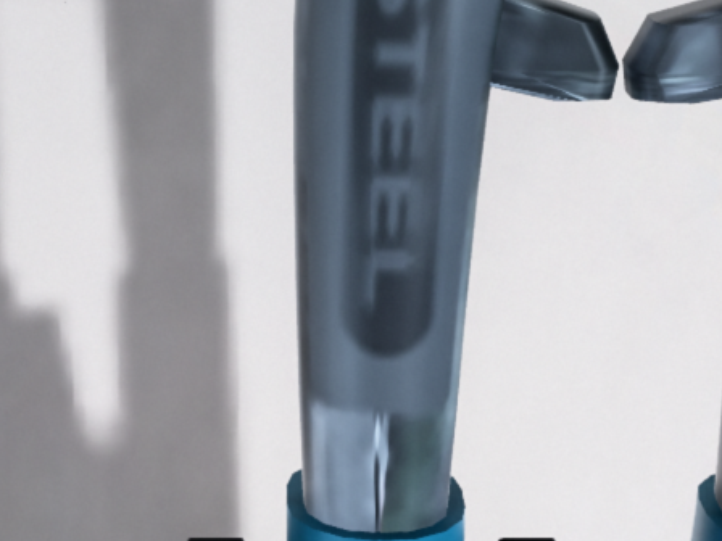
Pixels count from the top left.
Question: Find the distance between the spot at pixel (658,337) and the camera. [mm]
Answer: 251 mm.

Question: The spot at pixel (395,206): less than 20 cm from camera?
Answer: Yes.

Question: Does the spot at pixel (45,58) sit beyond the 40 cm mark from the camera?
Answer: No.

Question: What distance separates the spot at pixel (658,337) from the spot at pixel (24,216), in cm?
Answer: 9 cm.

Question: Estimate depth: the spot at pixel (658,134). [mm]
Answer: 247 mm.

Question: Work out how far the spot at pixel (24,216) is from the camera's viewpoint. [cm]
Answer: 20 cm.

